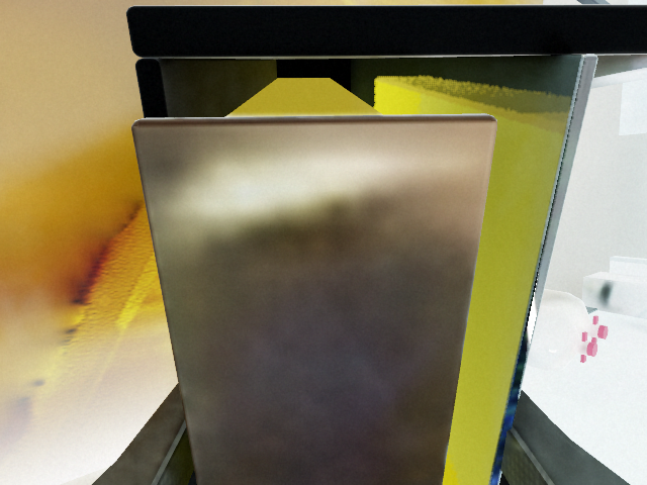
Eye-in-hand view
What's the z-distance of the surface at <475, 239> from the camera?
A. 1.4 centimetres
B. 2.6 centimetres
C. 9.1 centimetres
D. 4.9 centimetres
D
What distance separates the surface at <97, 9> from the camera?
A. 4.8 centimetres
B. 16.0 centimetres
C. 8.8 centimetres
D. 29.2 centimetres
D
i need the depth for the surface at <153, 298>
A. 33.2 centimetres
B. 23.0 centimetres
A
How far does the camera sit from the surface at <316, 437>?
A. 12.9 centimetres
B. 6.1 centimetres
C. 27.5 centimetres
B
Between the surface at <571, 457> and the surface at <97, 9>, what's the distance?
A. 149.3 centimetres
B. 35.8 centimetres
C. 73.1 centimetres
B
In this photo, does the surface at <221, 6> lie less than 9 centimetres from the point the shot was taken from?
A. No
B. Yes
B
